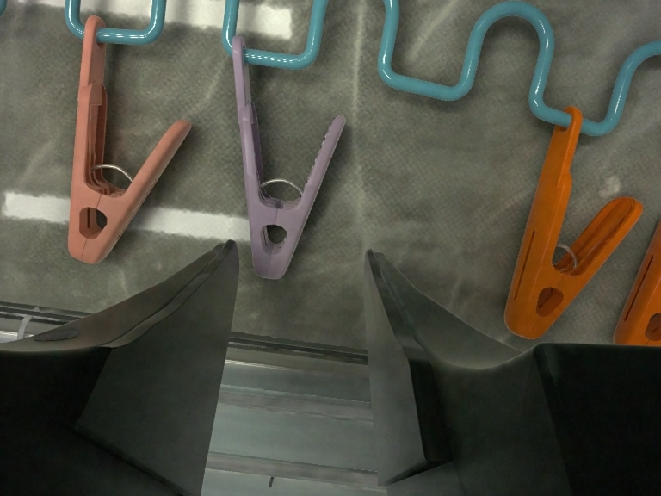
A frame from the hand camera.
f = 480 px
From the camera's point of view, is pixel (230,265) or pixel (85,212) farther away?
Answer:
Pixel (85,212)
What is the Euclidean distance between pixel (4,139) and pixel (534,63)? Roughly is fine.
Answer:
About 18 centimetres
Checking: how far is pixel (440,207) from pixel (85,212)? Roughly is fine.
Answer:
About 12 centimetres
